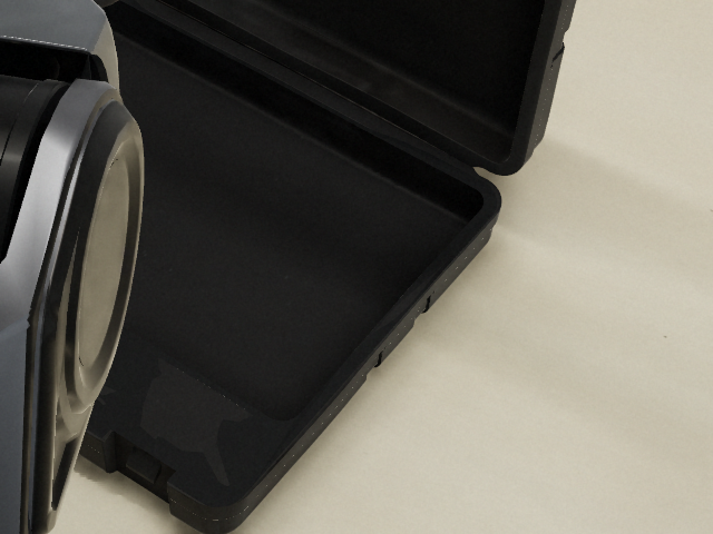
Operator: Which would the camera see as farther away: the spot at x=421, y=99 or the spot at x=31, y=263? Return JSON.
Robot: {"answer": "spot at x=421, y=99"}
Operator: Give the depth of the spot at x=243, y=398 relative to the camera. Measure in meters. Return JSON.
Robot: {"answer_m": 0.820}
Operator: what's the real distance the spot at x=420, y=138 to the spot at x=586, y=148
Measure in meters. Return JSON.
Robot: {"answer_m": 0.093}
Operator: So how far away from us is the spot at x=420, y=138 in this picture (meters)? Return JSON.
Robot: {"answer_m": 0.892}
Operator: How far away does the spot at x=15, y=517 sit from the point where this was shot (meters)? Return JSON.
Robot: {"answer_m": 0.322}
